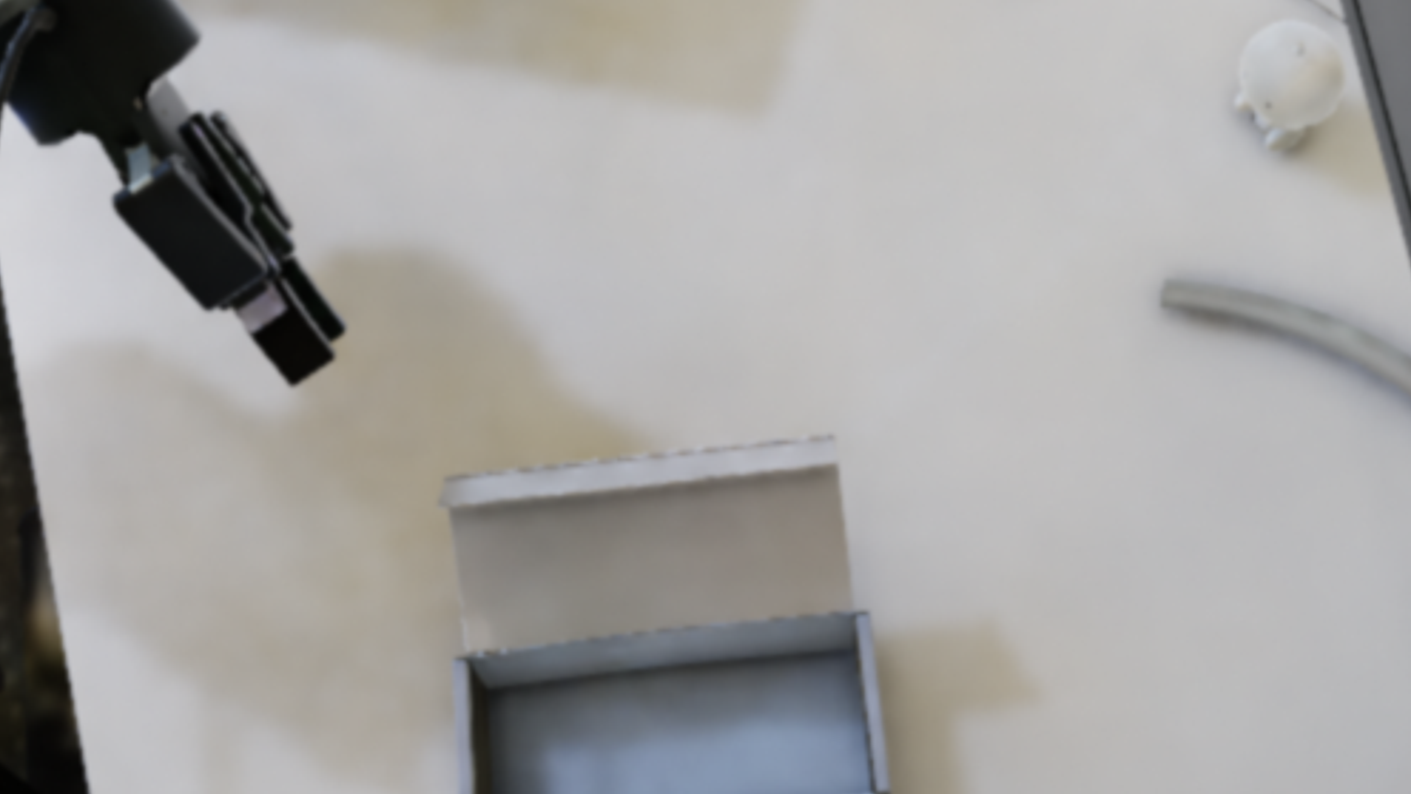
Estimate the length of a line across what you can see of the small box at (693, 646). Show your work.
Physical span ~ 17.2 cm
Opposite edges: (452, 672), (870, 628)
Apparent span = sqrt((870 - 452)**2 + (672 - 628)**2) = 420 px
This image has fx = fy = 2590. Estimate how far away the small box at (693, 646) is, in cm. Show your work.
Distance from the camera = focal length * physical span / apparent span = 2590 * 17.2 / 420 = 106.1 cm
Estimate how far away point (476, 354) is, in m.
1.181
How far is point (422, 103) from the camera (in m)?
1.240
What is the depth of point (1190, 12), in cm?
123.7
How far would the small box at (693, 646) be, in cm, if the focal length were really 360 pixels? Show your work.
Distance from the camera = focal length * physical span / apparent span = 360 * 17.2 / 420 = 14.7 cm
